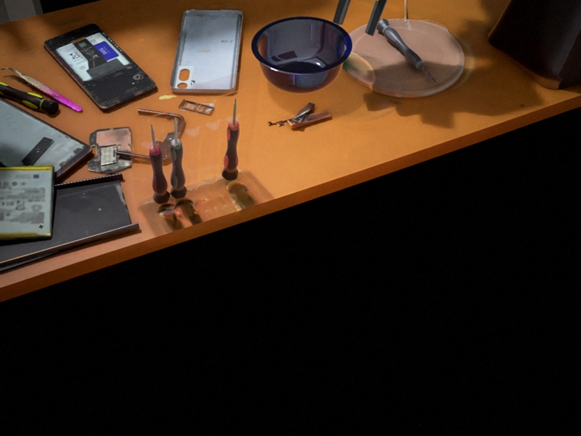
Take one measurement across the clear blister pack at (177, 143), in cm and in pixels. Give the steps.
Real size ≈ 12.6 cm
Edges: (131, 157), (255, 122)
Size in the image = √((255 - 131)² + (157 - 122)²) = 129 px
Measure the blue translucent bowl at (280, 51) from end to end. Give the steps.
Real size ≈ 11.2 cm
Edges: (254, 55), (349, 55)
Size in the image = 349 - 254 = 95 px
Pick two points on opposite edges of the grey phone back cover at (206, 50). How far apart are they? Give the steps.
Real size ≈ 8.1 cm
Edges: (177, 47), (238, 54)
Size in the image = √((238 - 177)² + (54 - 47)²) = 61 px
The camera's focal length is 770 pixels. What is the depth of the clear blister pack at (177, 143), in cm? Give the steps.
Depth = focal length · real size / size in the image = 770 · 12.6 / 129 = 75.2 cm
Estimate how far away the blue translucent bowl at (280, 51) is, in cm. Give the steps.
Depth = focal length · real size / size in the image = 770 · 11.2 / 95 = 90.8 cm
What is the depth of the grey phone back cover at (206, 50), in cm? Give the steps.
Depth = focal length · real size / size in the image = 770 · 8.1 / 61 = 102.2 cm
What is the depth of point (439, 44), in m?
1.00
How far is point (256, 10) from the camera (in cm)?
105.8
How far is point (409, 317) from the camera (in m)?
1.14
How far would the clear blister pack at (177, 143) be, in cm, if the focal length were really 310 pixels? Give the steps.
Depth = focal length · real size / size in the image = 310 · 12.6 / 129 = 30.3 cm
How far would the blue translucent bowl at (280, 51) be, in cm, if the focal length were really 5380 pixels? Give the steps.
Depth = focal length · real size / size in the image = 5380 · 11.2 / 95 = 634.3 cm
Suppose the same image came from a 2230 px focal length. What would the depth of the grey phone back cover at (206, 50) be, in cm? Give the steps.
Depth = focal length · real size / size in the image = 2230 · 8.1 / 61 = 296.1 cm
